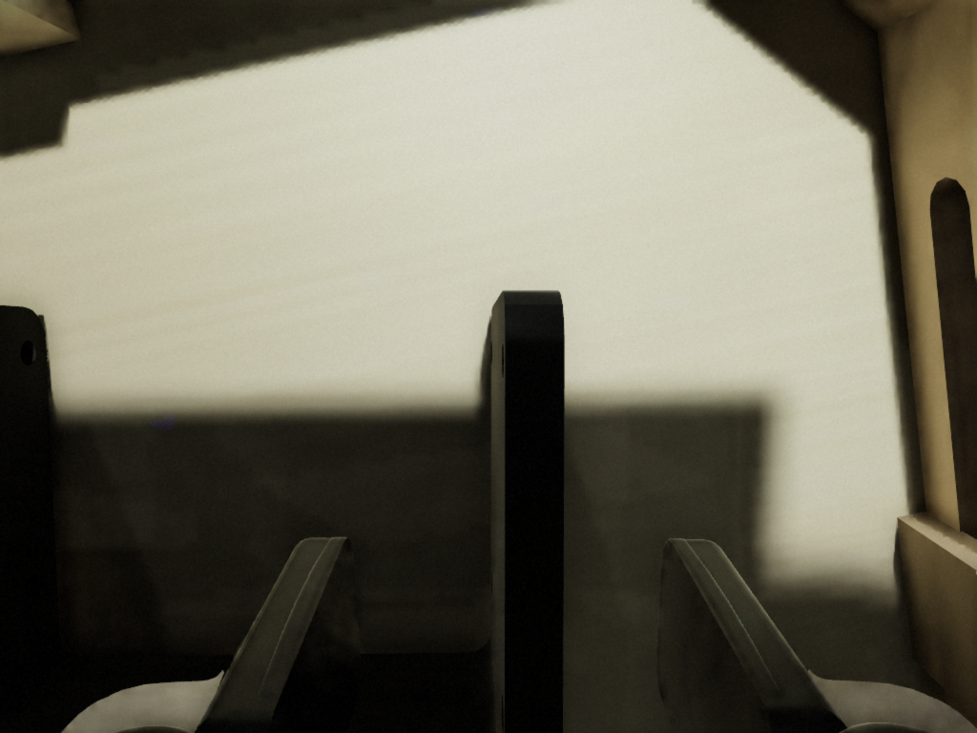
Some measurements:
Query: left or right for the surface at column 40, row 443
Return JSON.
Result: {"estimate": "left"}
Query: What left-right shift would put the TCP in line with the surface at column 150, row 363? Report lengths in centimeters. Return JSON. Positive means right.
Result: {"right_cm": -6.1}
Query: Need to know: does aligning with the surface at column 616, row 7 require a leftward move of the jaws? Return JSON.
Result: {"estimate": false}
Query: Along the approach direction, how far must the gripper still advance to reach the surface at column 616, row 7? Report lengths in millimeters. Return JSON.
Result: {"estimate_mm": 40}
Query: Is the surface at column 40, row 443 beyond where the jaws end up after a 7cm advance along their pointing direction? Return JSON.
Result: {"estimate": false}
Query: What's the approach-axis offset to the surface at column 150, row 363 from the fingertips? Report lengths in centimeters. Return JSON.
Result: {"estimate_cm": 3.8}
